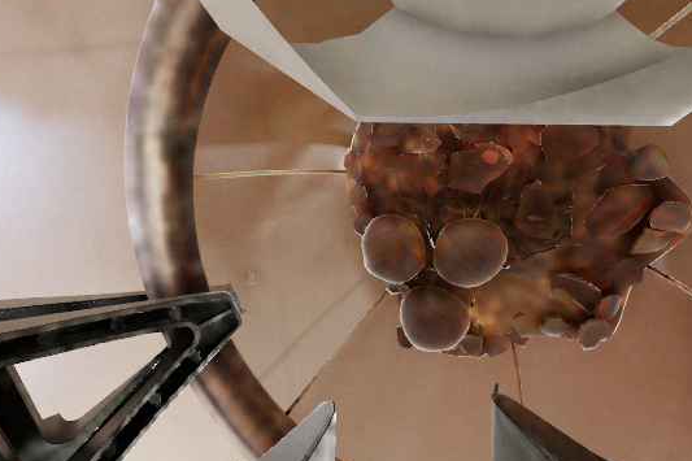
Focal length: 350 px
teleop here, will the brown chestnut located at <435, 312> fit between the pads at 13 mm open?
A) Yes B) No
B
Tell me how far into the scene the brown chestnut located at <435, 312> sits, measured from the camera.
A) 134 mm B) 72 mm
A
